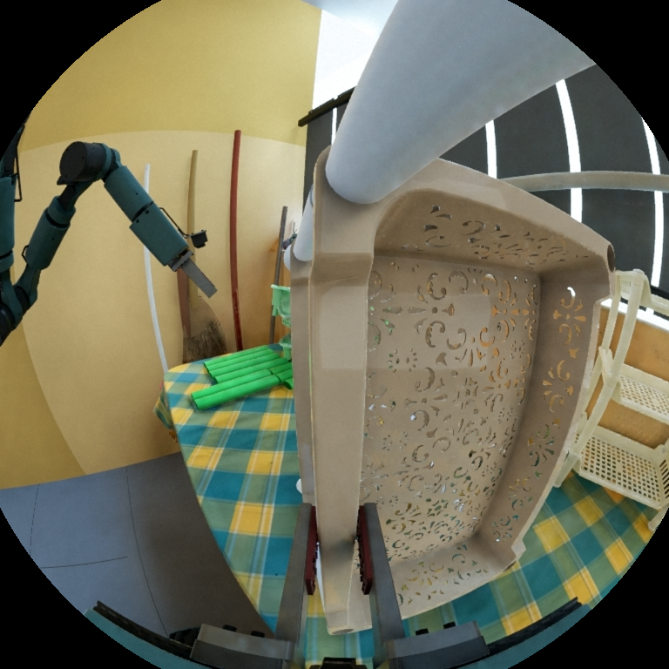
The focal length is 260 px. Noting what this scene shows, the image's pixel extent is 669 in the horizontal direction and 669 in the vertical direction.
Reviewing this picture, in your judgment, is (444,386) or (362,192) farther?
(444,386)

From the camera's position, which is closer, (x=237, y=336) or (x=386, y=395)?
(x=386, y=395)

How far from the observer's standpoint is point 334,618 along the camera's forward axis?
0.319ft

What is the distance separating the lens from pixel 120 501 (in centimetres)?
67.7

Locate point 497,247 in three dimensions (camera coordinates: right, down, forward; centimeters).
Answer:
(7.1, -3.8, 9.3)

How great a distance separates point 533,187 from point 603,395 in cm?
39.6

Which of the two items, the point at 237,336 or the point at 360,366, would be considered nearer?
the point at 360,366

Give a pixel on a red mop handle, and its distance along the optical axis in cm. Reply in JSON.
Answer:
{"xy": [237, 155], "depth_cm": 84.0}

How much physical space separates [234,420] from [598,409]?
568 mm

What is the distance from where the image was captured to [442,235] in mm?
86

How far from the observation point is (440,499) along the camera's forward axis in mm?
141

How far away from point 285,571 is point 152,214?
429 mm

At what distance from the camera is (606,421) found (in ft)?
0.919

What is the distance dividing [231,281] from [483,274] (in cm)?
104.2

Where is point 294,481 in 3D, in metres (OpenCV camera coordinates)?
(-0.053, 0.197, 0.308)

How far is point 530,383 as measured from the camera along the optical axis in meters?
0.140

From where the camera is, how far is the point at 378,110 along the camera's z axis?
0.90 inches

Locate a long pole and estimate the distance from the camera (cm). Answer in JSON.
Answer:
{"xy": [577, 182], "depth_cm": 26.7}

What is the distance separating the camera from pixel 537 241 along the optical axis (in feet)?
0.261
